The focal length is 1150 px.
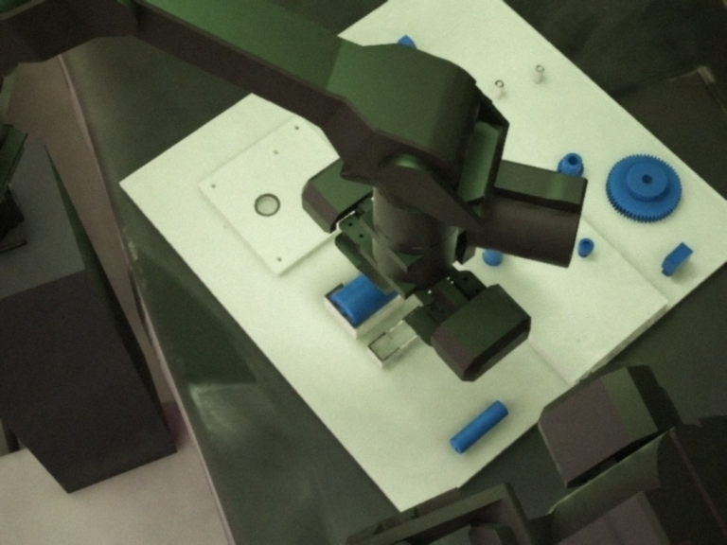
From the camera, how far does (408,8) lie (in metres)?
1.068

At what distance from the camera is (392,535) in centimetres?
41.0

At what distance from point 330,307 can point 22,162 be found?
1.018ft

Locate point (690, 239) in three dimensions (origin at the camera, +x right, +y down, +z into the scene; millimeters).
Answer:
(272, -27, 962)

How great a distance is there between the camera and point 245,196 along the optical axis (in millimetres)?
972

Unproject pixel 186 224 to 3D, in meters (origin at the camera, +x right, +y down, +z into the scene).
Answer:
(-0.148, -0.040, 0.970)

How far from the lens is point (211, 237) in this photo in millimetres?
964

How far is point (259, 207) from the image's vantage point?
0.976 m

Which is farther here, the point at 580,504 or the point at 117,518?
the point at 117,518

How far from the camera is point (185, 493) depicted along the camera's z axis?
4.612 ft

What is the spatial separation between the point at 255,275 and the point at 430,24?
0.297 metres

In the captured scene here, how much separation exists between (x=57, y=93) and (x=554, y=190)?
4.662ft

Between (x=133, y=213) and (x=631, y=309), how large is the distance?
421 mm

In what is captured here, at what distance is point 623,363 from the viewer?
54.0cm

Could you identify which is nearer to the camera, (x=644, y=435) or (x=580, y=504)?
(x=580, y=504)

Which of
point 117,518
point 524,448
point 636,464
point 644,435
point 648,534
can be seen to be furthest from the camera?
point 117,518

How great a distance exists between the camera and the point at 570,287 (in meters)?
0.928

